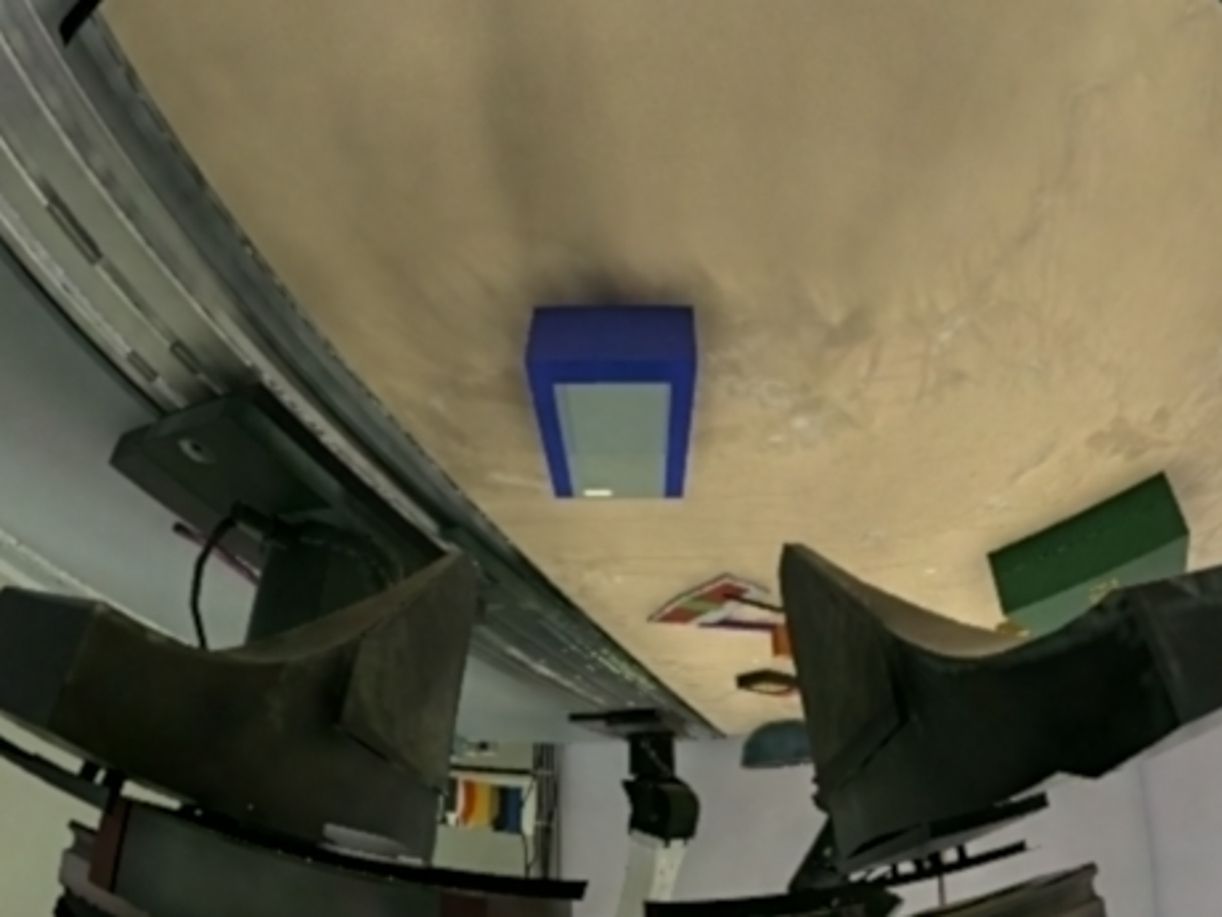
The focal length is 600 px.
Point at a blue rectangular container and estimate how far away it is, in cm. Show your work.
Pixel: (584, 417)
Opposite edges: (533, 401), (693, 401)
Apparent span = 693 - 533 = 160 px
True span ≈ 4.6 cm
Distance from the camera = focal length · true span / apparent span = 600 · 4.6 / 160 = 17.2 cm
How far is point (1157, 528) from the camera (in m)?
0.251
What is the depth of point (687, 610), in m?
0.364
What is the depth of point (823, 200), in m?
0.140
